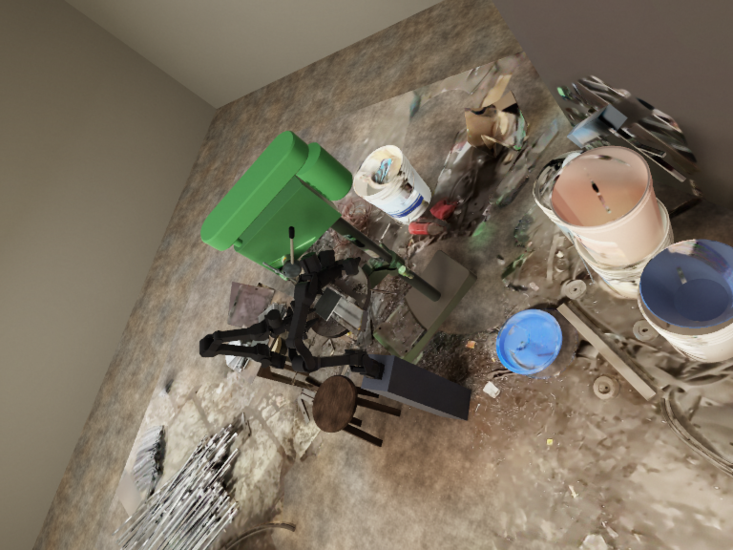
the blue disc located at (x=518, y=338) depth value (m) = 2.24
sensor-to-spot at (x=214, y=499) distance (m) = 3.06
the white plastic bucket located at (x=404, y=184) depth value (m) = 2.77
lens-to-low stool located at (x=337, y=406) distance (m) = 2.29
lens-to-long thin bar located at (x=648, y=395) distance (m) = 1.83
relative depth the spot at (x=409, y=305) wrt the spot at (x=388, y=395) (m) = 0.69
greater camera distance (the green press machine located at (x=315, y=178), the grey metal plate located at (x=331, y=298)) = grey metal plate
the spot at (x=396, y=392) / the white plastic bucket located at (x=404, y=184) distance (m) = 1.30
